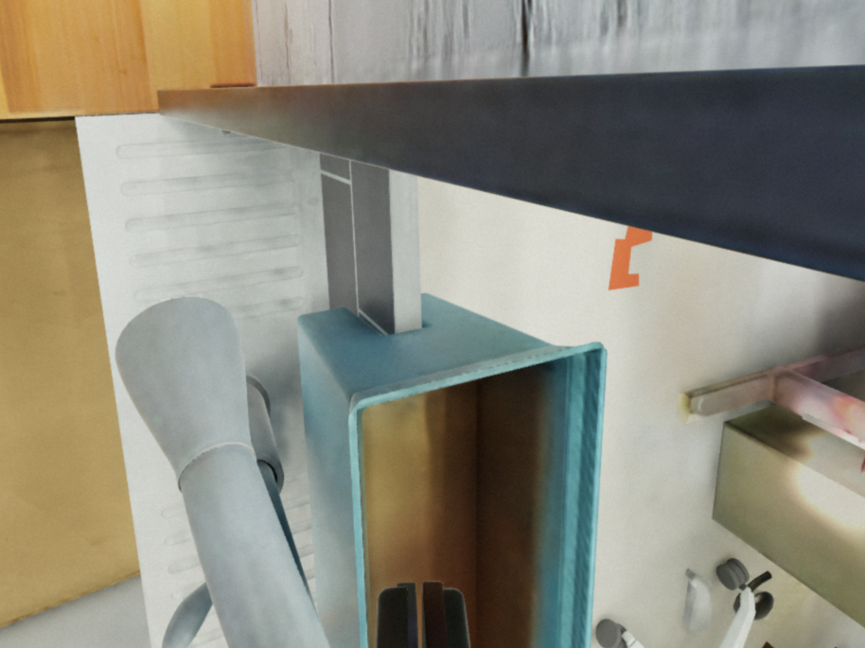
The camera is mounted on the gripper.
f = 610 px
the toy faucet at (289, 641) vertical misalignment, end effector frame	down: 16 mm
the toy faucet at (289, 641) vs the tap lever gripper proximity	the toy faucet
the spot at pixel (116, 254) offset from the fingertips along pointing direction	196 mm
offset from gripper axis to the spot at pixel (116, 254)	left: 146 mm; up: 32 mm
